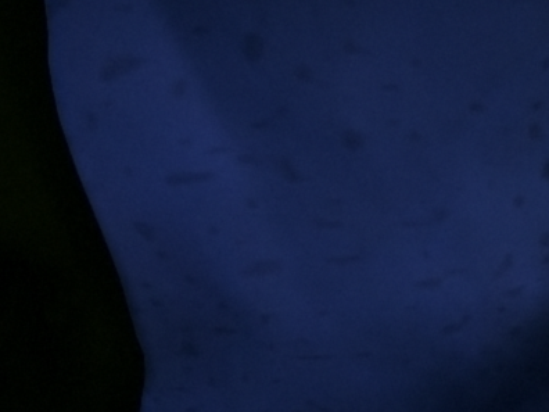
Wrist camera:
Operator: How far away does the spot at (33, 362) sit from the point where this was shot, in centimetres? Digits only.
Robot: 10.6
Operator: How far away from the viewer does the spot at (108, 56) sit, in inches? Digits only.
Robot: 3.2
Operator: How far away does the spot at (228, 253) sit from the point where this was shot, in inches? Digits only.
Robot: 3.5
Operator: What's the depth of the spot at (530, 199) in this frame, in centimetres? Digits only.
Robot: 8.8
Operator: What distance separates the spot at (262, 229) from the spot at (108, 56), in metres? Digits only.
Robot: 0.026
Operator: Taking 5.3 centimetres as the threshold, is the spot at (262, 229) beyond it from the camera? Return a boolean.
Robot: True
